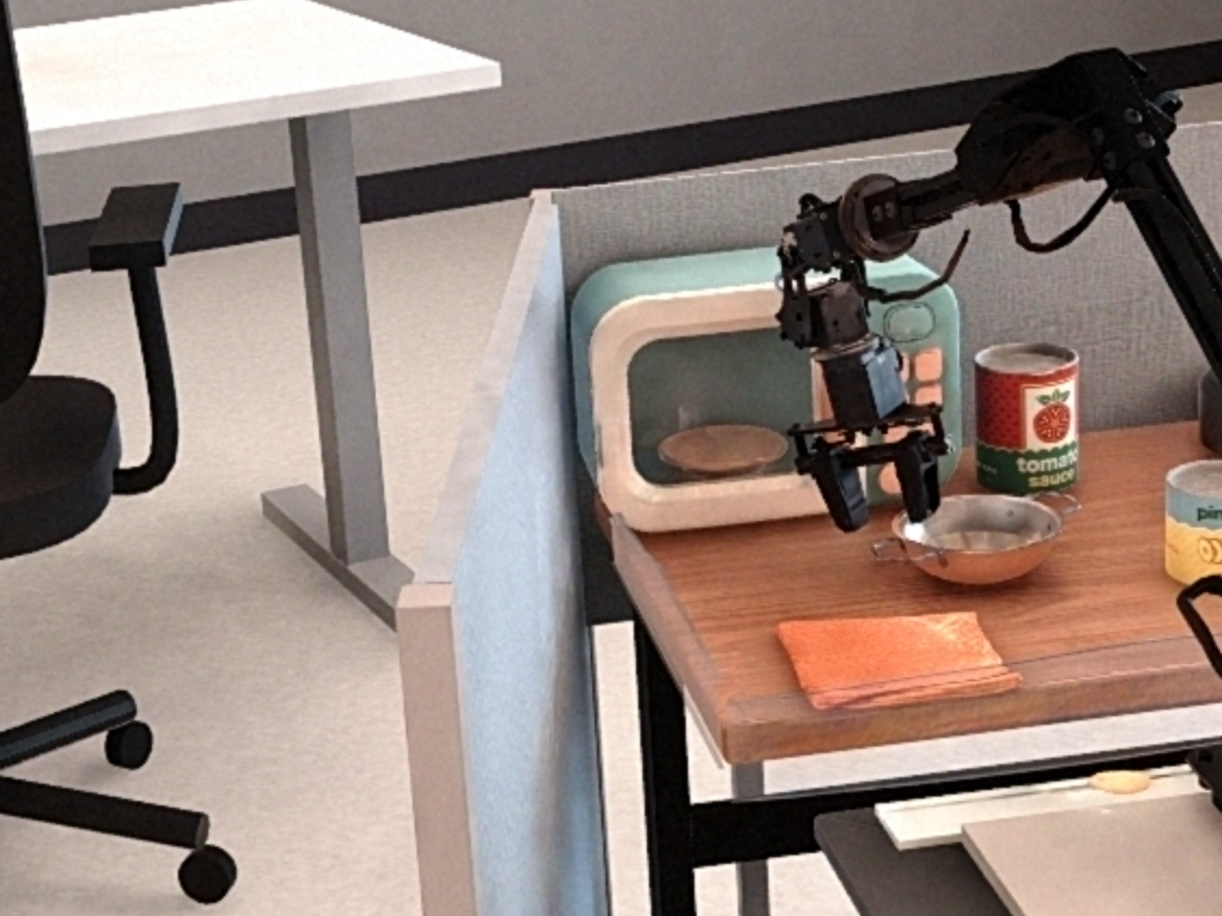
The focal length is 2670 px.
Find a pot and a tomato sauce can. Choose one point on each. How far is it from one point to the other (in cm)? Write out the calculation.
Pot: pixel (940, 545), depth ≈ 159.3 cm
Tomato sauce can: pixel (1029, 387), depth ≈ 166.3 cm
Offset in the image plane ≈ 11.8 cm
Depth offset = 166.3 - 159.3 = 7.0 cm
Straight-line distance = √(offset in the image plane² + depth offset²) = √(11.8² + 7.0²) = 13.7 cm
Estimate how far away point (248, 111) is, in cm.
296.2
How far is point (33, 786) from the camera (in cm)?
273.8
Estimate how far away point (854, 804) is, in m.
1.800
